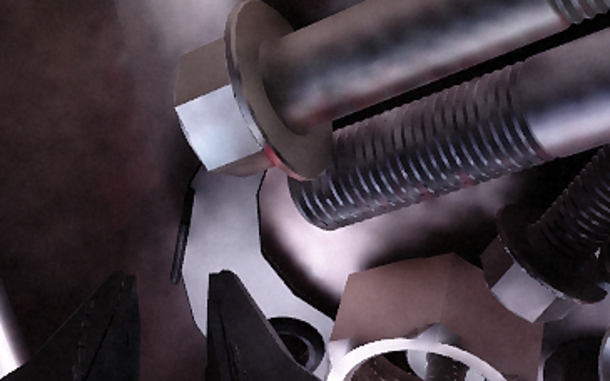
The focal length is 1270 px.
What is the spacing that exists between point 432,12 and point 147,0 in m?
0.04

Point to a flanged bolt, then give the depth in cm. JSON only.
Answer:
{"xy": [545, 278], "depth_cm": 13.6}

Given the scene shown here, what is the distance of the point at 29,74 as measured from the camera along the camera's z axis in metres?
0.13

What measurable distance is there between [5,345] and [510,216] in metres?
0.06

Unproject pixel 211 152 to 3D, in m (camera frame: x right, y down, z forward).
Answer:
(-0.010, -0.004, 0.131)

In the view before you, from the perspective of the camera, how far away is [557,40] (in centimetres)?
13.4

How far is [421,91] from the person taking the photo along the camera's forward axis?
0.14 meters

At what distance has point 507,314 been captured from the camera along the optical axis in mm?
152

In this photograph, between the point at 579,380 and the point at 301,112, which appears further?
the point at 579,380

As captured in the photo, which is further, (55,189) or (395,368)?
(395,368)

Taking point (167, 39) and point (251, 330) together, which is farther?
point (167, 39)

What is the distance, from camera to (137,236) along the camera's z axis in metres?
0.15

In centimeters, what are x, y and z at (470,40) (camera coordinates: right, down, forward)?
(1.6, -1.4, 12.0)

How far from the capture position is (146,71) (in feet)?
0.47

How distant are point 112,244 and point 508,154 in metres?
0.05

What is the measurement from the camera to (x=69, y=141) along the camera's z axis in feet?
0.46

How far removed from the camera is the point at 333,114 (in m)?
0.13
